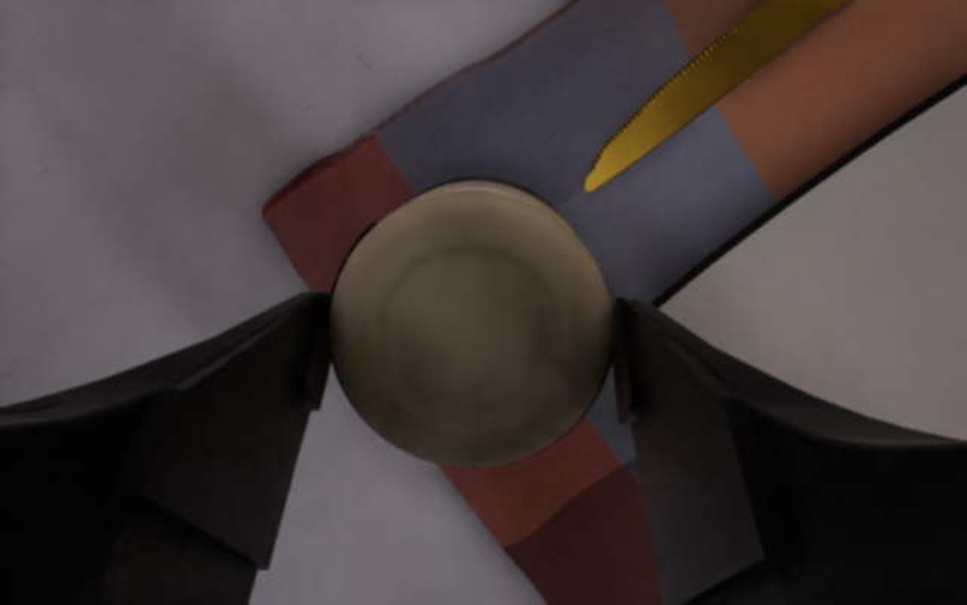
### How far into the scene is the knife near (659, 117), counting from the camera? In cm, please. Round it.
about 21 cm

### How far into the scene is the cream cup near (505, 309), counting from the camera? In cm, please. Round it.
about 14 cm

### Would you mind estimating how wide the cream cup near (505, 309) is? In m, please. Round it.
about 0.07 m

